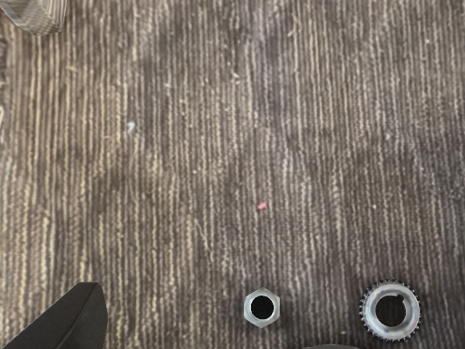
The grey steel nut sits 22.4 cm from the gripper's fingertips.
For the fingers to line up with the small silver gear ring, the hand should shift 4.1 cm right.
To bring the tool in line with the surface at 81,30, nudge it left.
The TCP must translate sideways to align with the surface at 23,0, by 13.4 cm left.
